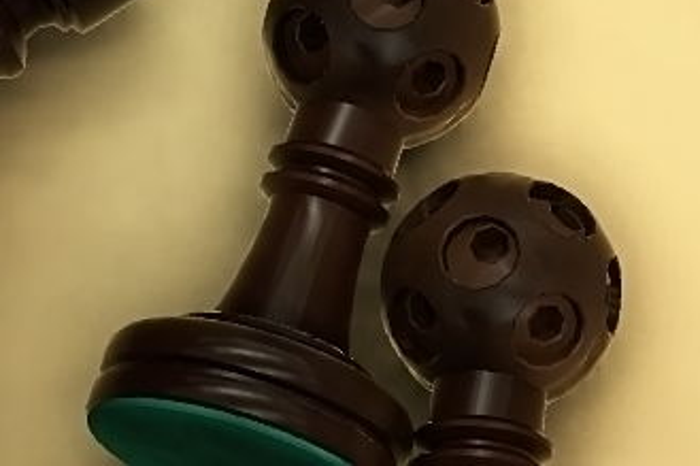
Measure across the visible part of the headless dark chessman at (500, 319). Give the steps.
Physical size ≈ 2.2 cm
Edge pixels: (381, 319), (619, 319)
Apparent size = 619 - 381 = 238 px
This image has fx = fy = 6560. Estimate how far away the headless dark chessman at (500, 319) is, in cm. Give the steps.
Depth = focal length × physical size / apparent size = 6560 × 2.2 / 238 = 60.6 cm
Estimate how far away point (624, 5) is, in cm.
61.0
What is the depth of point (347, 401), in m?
0.574
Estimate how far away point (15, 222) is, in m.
0.607
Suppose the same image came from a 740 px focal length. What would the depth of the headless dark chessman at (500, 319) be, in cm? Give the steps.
Depth = focal length × physical size / apparent size = 740 × 2.2 / 238 = 6.8 cm
